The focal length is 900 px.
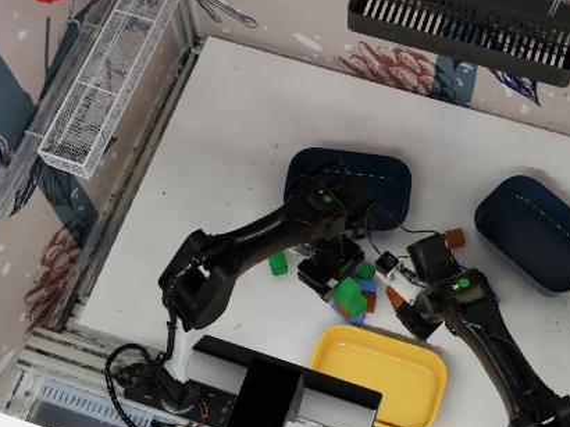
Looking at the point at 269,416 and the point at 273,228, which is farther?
the point at 273,228

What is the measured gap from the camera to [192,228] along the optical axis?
1821mm

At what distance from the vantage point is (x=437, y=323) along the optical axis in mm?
1448

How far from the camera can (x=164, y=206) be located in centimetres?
184.6

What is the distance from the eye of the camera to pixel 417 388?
1647 millimetres

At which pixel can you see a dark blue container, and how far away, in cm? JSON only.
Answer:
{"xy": [535, 213], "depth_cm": 179.2}

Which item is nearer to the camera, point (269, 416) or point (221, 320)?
point (269, 416)

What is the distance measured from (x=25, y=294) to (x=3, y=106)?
0.393 metres

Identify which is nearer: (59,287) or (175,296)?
(175,296)

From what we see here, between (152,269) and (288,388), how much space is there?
114.0 cm

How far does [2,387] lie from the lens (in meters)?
1.689

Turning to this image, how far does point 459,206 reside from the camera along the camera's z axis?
5.943 feet

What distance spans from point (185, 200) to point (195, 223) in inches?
2.15

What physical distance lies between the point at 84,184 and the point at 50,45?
1.116ft

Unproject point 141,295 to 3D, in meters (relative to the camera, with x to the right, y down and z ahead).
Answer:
(-0.279, 0.160, 1.763)

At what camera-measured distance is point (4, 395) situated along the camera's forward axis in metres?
1.687

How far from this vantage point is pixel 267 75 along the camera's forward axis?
1972 mm

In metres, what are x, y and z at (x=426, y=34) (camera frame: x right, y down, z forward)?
(0.242, -0.305, 1.555)
